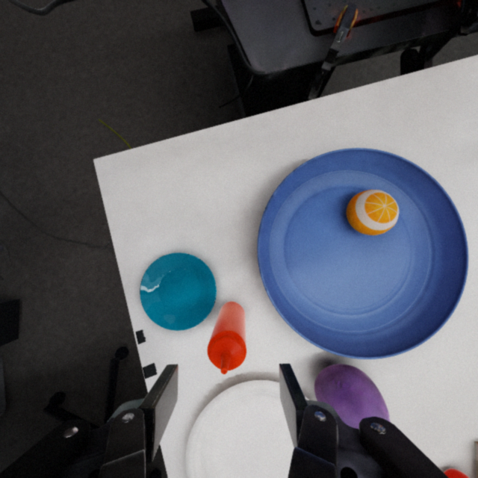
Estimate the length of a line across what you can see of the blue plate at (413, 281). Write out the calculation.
True size ≈ 25.6 cm
Edges: (362, 147), (362, 359)
Size in pixels = 359 - 147 = 212 px
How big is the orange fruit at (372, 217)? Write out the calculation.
True size ≈ 5.5 cm
Edges: (372, 189), (372, 235)
Size in pixels = 235 - 189 = 46 px
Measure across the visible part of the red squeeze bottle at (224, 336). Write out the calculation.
True size ≈ 3.3 cm
Edges: (212, 332), (246, 343)
Size in pixels = √((246 - 212)² + (343 - 332)²) = 36 px
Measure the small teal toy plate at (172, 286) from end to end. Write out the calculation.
True size ≈ 10.0 cm
Edges: (178, 252), (178, 330)
Size in pixels = 330 - 252 = 78 px
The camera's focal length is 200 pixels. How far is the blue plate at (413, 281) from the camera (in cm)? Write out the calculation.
Distance from the camera = focal length × true size / size in pixels = 200 × 25.6 / 212 = 24.2 cm
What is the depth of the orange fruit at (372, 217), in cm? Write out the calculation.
Distance from the camera = focal length × true size / size in pixels = 200 × 5.5 / 46 = 23.9 cm
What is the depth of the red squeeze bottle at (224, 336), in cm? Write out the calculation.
Distance from the camera = focal length × true size / size in pixels = 200 × 3.3 / 36 = 18.3 cm
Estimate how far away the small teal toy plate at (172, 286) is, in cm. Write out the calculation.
Distance from the camera = focal length × true size / size in pixels = 200 × 10.0 / 78 = 25.6 cm
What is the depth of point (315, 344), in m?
0.227
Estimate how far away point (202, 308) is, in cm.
25.9
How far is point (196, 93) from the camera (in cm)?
110.0
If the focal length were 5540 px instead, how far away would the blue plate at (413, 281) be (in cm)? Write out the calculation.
Distance from the camera = focal length × true size / size in pixels = 5540 × 25.6 / 212 = 669.0 cm
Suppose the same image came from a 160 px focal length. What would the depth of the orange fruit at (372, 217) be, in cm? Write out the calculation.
Distance from the camera = focal length × true size / size in pixels = 160 × 5.5 / 46 = 19.1 cm
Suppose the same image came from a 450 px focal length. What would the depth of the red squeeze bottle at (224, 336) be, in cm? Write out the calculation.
Distance from the camera = focal length × true size / size in pixels = 450 × 3.3 / 36 = 41.2 cm
